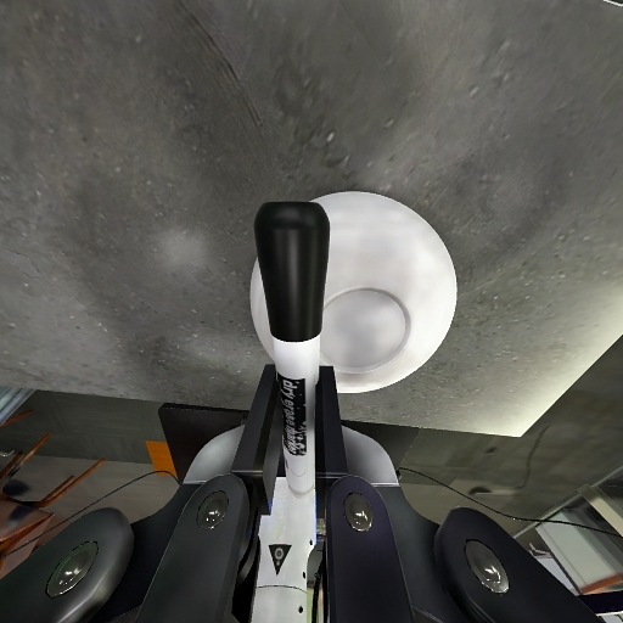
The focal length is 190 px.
### nearer the camera? the spot at pixel (83, 372) or the spot at pixel (495, 16)
The spot at pixel (495, 16).

### Are the camera and the spot at pixel (386, 11) more than 5.7 cm apart? Write 1 for yes and 0 for no.
1

### Is the spot at pixel (478, 59) or the spot at pixel (595, 253) the nearer one?
The spot at pixel (478, 59).

### In this picture, how far from the camera is the spot at pixel (464, 35), in centimetres? Roughly is fine.
11 cm.

### What's the distance between the spot at pixel (495, 16) and the spot at pixel (464, 35), in centimetres? Roughly is fine.
2 cm.

### From where this photo was taken, how far away is the spot at pixel (267, 37), in centimetres? Roughly is fine.
11 cm.

